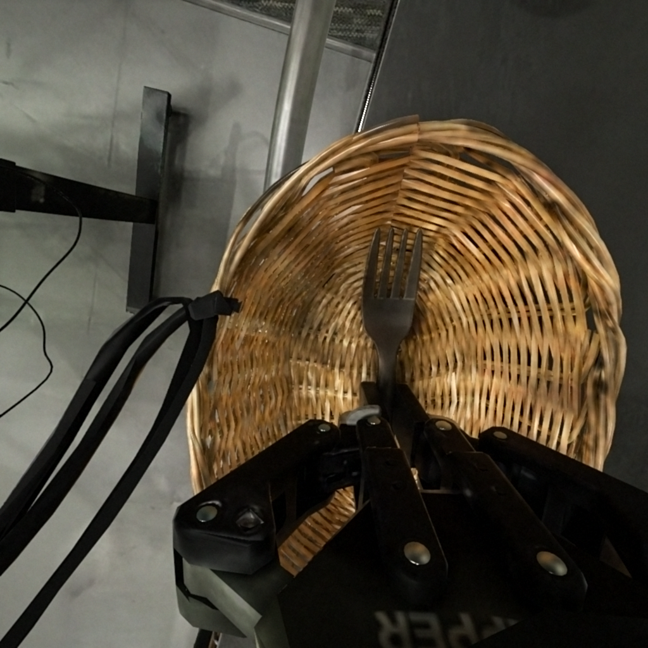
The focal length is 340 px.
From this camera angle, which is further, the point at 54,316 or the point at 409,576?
the point at 54,316

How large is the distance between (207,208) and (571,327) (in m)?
1.010

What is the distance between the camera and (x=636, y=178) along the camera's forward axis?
162mm

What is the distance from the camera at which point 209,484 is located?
13.3 cm

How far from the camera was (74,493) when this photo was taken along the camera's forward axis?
1.198 m

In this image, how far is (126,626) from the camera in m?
1.341

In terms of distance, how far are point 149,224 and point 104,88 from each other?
0.368 m

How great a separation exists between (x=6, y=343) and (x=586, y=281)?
1.445 m

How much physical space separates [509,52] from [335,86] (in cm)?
92.4

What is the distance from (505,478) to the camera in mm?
90

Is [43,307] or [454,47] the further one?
[43,307]

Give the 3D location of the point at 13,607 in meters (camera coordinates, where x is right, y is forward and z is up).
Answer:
(-1.190, 1.313, -1.088)

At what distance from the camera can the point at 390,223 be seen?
0.145 meters

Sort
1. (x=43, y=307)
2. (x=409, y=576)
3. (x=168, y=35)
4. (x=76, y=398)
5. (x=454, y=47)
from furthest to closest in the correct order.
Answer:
(x=43, y=307)
(x=168, y=35)
(x=454, y=47)
(x=76, y=398)
(x=409, y=576)

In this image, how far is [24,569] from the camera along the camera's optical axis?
1272mm

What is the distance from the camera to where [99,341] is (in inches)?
42.17

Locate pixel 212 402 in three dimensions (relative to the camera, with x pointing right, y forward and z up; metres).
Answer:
(-0.043, 0.132, -0.030)
